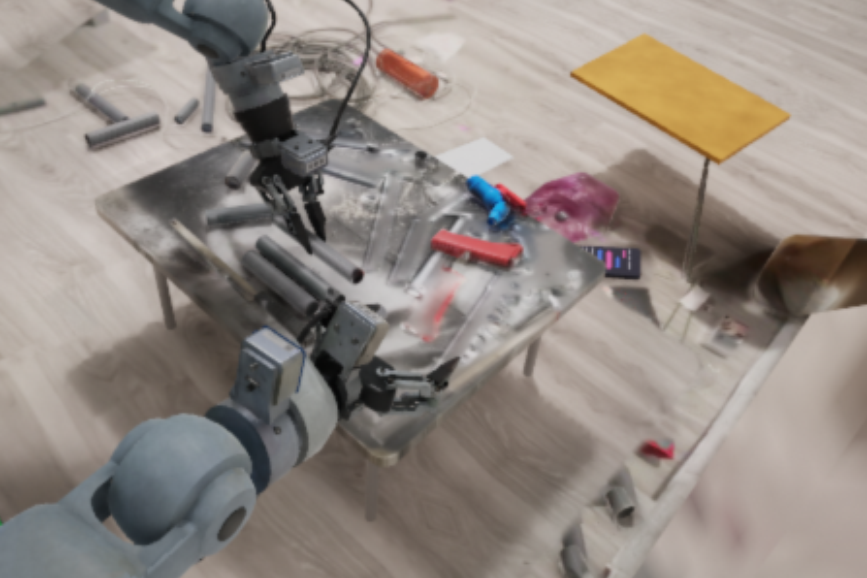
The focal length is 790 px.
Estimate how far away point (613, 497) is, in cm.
106.5
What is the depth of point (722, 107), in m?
1.431
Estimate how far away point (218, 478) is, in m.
0.537
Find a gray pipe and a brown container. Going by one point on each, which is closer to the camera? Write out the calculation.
Gray pipe: pixel (266, 270), depth ~ 99.4 cm
Brown container: pixel (800, 284), depth ~ 135.4 cm
Depths: 99.4 < 135.4
Closer to the camera: gray pipe
